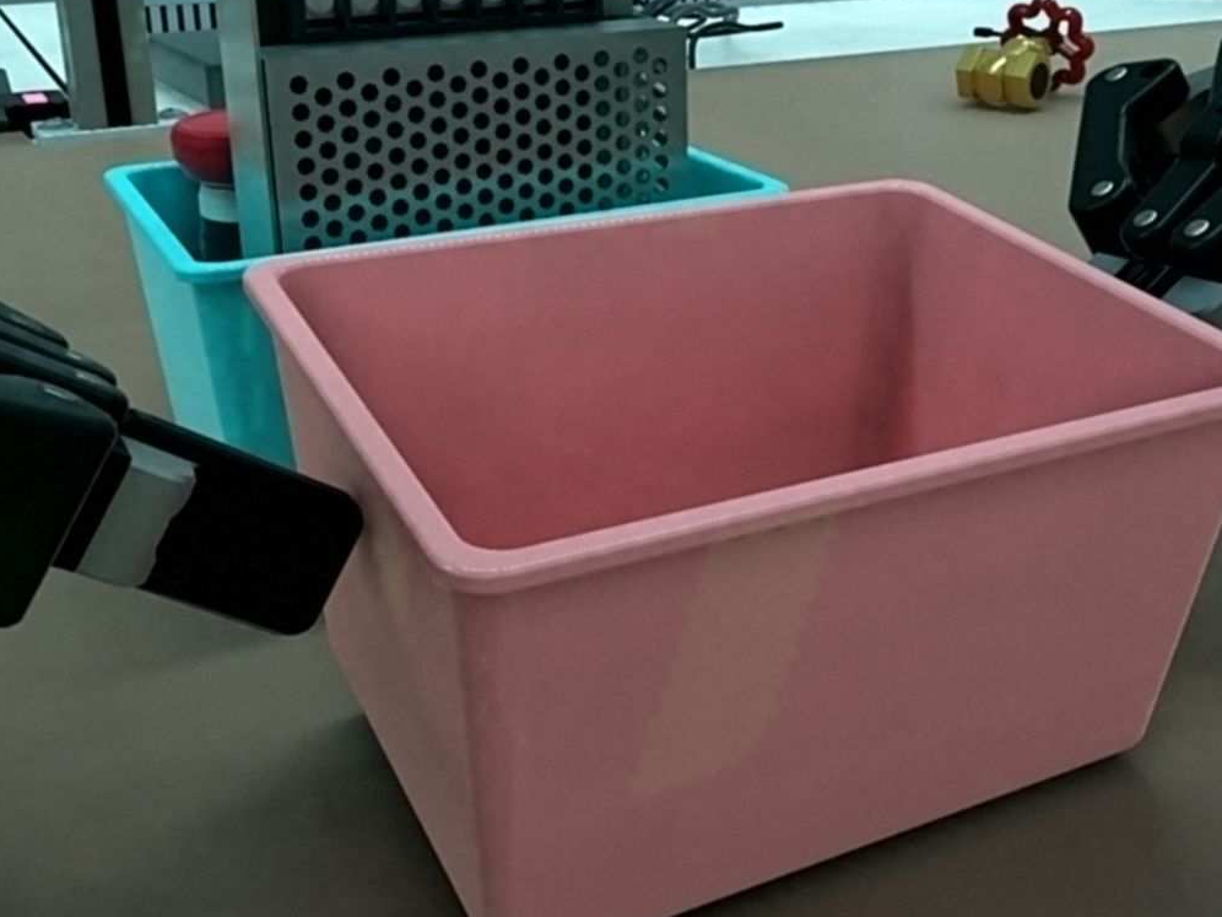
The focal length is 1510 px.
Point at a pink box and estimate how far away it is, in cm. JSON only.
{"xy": [747, 444], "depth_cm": 31.5}
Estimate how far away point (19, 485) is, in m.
0.167
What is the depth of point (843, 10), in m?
1.414
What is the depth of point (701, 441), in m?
0.309
